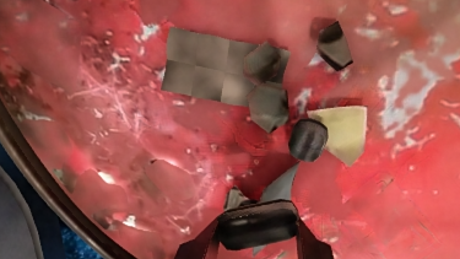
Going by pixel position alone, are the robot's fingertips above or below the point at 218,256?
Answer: Above.
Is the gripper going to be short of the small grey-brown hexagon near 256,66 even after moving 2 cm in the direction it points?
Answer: Yep.
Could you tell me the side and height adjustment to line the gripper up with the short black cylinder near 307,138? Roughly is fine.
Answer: Right 3 cm / up 3 cm.
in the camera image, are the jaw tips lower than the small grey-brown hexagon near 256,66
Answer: Yep.
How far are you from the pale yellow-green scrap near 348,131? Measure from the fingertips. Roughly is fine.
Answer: 8 cm.
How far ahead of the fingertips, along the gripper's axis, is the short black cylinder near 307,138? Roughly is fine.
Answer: 3 cm.
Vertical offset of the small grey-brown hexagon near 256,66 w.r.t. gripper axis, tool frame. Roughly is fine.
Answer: Up 7 cm.
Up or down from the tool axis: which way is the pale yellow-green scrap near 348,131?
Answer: Up.
